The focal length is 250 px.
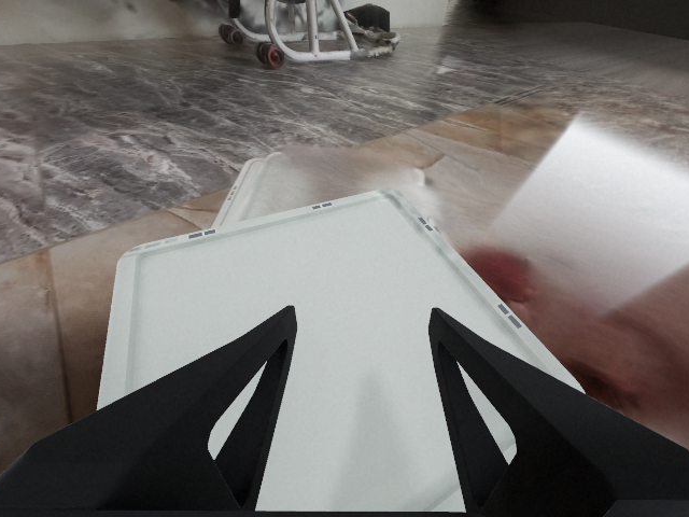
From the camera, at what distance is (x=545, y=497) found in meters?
0.042

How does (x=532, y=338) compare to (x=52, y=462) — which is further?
(x=532, y=338)

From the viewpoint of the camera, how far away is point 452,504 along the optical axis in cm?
12.1

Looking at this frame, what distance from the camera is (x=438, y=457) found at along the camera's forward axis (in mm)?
136

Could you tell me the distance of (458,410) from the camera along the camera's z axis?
3.28 inches

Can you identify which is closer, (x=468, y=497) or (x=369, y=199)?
(x=468, y=497)

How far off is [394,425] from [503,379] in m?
0.118

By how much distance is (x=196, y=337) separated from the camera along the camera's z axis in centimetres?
18.2

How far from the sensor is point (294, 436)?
0.474 feet

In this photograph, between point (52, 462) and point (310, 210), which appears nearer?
point (52, 462)

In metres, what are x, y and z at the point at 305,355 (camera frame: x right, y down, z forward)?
(-0.026, 0.068, 0.174)

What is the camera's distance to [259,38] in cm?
111.8

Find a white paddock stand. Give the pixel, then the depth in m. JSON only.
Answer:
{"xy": [387, 44], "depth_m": 1.176}

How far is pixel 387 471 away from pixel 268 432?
8.9 centimetres

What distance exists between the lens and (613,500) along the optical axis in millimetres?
31

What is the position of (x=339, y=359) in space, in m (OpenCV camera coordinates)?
(-0.002, 0.071, 0.172)

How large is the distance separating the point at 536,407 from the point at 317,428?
13.5 centimetres

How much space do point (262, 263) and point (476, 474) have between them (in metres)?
0.200
